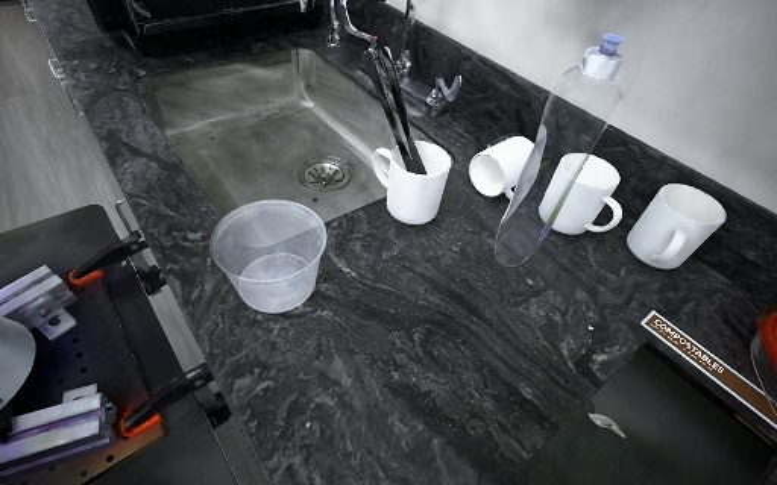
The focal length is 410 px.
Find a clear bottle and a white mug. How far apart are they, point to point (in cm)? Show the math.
Clear bottle: pixel (569, 138), depth ~ 39.9 cm
White mug: pixel (698, 217), depth ~ 54.2 cm
Difference in the image plane ~ 24.5 cm
Depth difference = 54.2 - 39.9 = 14.3 cm
Total distance = sqrt(difference in the image plane**2 + depth difference**2) = sqrt(24.5**2 + 14.3**2) = 28.4 cm
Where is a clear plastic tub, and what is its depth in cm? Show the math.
Location: (255, 243)
Opposite edges: (242, 206), (309, 296)
Span in pixels = sqrt((309 - 242)**2 + (296 - 206)**2) = 112 px
Real span ~ 12.6 cm
Distance from the camera = focal length * real span / span in pixels = 410 * 12.6 / 112 = 46.1 cm
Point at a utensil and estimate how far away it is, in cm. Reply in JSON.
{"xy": [389, 111], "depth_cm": 51.4}
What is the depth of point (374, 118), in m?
0.840
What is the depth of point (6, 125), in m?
2.026
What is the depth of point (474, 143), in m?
0.725
